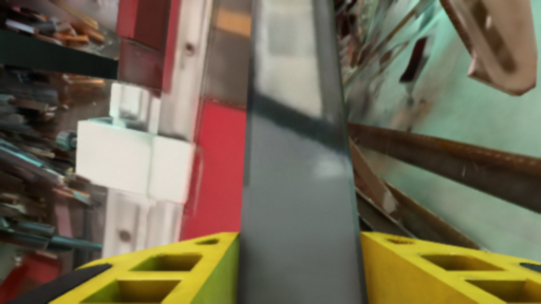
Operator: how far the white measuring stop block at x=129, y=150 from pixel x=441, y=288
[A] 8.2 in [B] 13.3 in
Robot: A
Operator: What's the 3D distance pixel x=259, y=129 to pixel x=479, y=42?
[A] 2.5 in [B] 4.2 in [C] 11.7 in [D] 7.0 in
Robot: D
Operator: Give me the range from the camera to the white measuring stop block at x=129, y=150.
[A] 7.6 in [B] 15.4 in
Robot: A
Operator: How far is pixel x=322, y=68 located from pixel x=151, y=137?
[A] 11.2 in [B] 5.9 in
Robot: B
